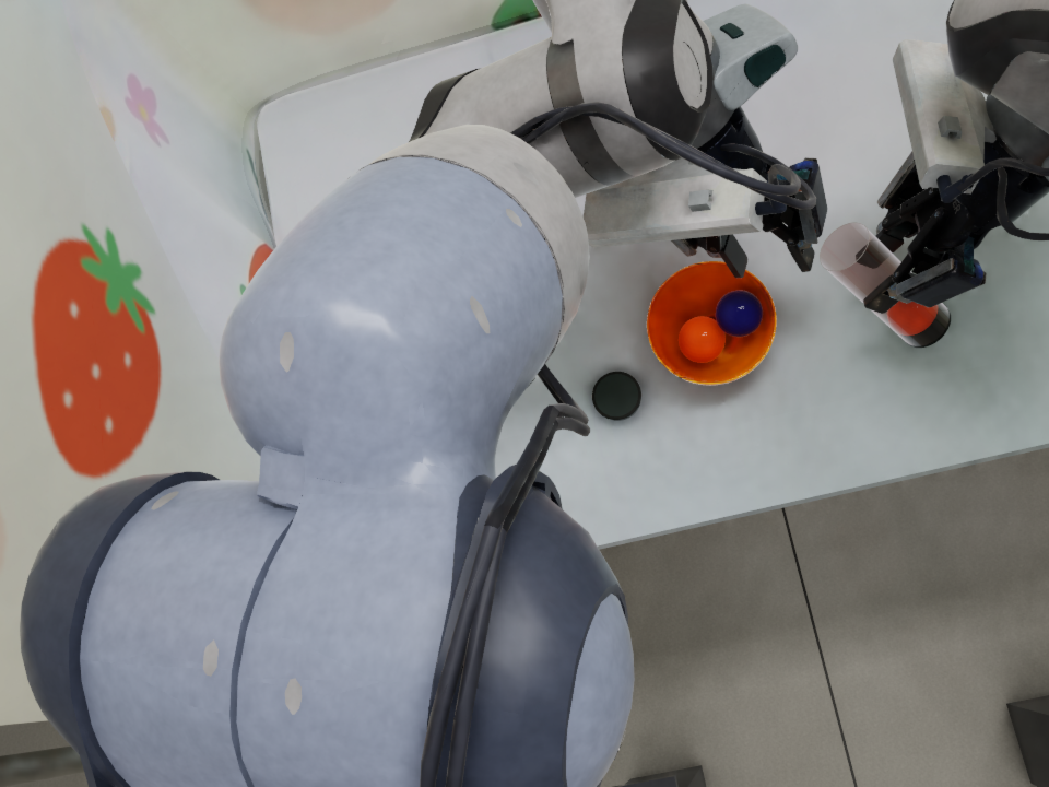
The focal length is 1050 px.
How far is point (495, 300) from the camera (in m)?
0.368
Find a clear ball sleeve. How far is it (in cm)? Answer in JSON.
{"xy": [870, 259], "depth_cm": 83.5}
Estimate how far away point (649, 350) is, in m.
1.002
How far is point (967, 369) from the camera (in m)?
0.937
